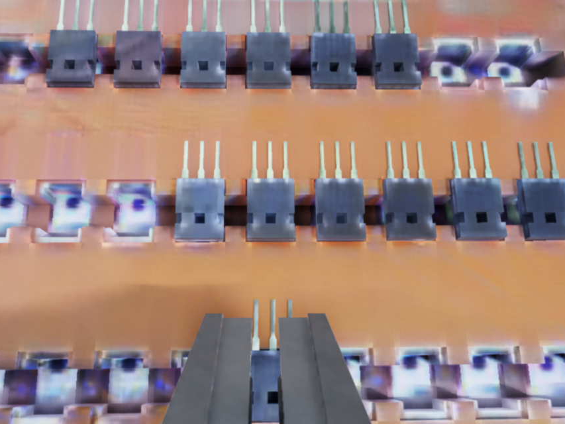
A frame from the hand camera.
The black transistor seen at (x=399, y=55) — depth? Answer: 7.8 inches
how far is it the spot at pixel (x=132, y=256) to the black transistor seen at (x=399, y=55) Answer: 4.7 inches
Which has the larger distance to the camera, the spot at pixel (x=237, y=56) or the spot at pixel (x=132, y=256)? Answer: The spot at pixel (x=237, y=56)
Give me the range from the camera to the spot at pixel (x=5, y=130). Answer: 7.2 inches
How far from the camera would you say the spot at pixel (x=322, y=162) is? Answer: 7.4 inches
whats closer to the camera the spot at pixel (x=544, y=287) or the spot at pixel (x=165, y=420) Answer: The spot at pixel (x=165, y=420)
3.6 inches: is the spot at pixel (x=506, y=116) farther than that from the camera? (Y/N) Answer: Y
